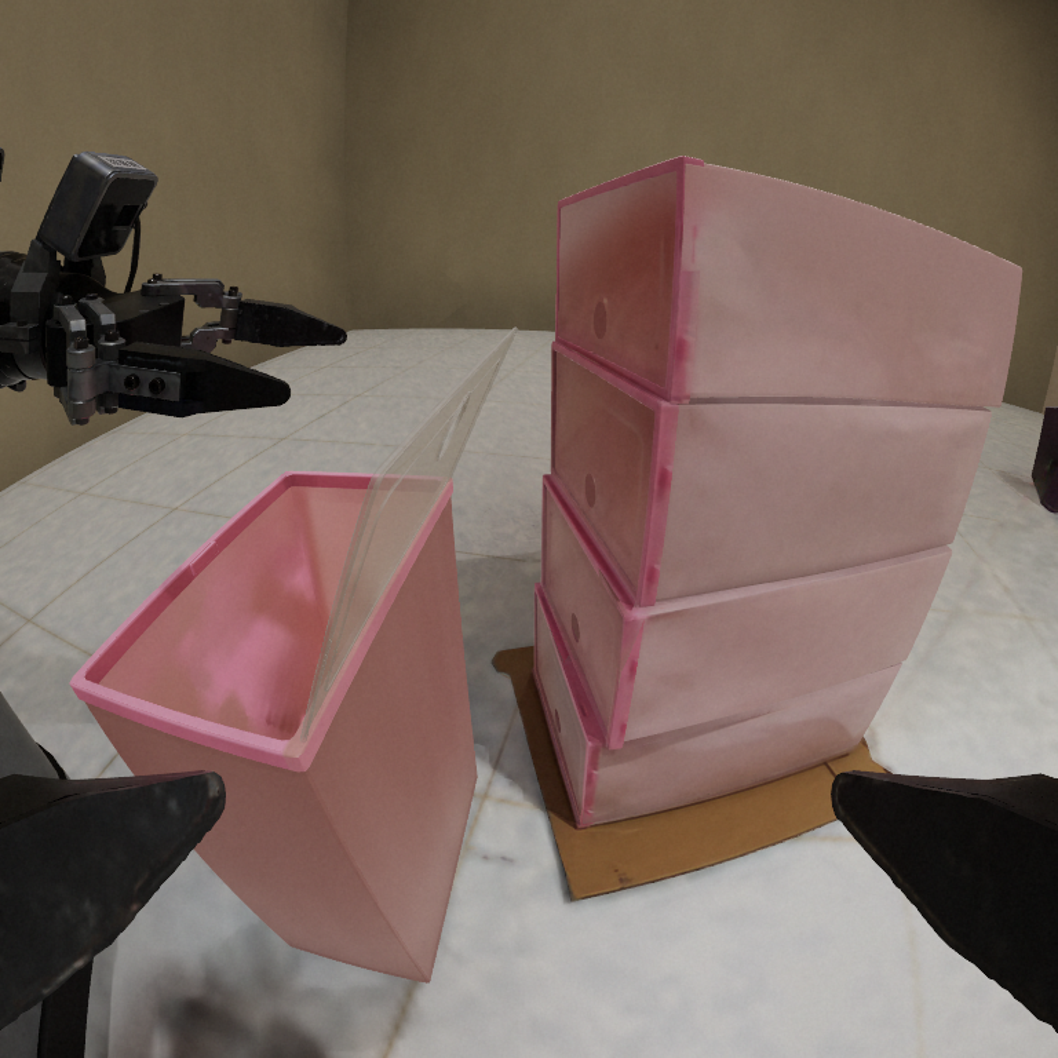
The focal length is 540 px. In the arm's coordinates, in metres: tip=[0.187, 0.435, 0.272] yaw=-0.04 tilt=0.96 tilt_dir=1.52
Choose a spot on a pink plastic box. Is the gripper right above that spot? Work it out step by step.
Pink plastic box: pixel (318, 759)
Where the gripper would land: (525, 1035)
Offset right in the image ≈ -0.069 m
Offset up in the image ≈ 0.049 m
Image right, in the arm's axes = (cos(yaw), sin(yaw)) = (cos(-0.04), sin(-0.04)) = (0.999, -0.040)
Image up, in the arm's axes = (-sin(yaw), cos(yaw)) = (0.040, 0.999)
Move = offset right * image right + offset up * image up = -0.069 * (0.999, -0.040) + 0.049 * (0.040, 0.999) = (-0.067, 0.052) m
Target = tip + move = (0.187, 0.435) + (-0.067, 0.052) = (0.120, 0.487) m
Distance to move = sqrt((-0.067)^2 + 0.052^2) = 0.085 m
Lined up (within 0.02 m)? 0.085 >= 0.02, so no
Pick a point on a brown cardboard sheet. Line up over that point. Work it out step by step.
Brown cardboard sheet: pixel (768, 821)
Where the gripper would land: (525, 1035)
Offset right in the image ≈ 0.213 m
Offset up in the image ≈ 0.165 m
Image right, in the arm's axes = (cos(yaw), sin(yaw)) = (cos(-0.04), sin(-0.04)) = (0.999, -0.040)
Image up, in the arm's axes = (-sin(yaw), cos(yaw)) = (0.040, 0.999)
Move = offset right * image right + offset up * image up = 0.213 * (0.999, -0.040) + 0.165 * (0.040, 0.999) = (0.219, 0.156) m
Target = tip + move = (0.187, 0.435) + (0.219, 0.156) = (0.406, 0.591) m
Distance to move = sqrt(0.219^2 + 0.156^2) = 0.269 m
Lined up before moving (within 0.02 m)? 0.269 >= 0.02, so no
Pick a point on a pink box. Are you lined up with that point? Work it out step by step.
Pink box: pixel (799, 475)
Where the gripper would land: (525, 1035)
Offset right in the image ≈ 0.153 m
Offset up in the image ≈ 0.203 m
Image right, in the arm's axes = (cos(yaw), sin(yaw)) = (cos(-0.04), sin(-0.04)) = (0.999, -0.040)
Image up, in the arm's axes = (-sin(yaw), cos(yaw)) = (0.040, 0.999)
Move = offset right * image right + offset up * image up = 0.153 * (0.999, -0.040) + 0.203 * (0.040, 0.999) = (0.161, 0.197) m
Target = tip + move = (0.187, 0.435) + (0.161, 0.197) = (0.348, 0.632) m
Distance to move = sqrt(0.161^2 + 0.197^2) = 0.254 m
Lined up (within 0.02 m)? 0.254 >= 0.02, so no
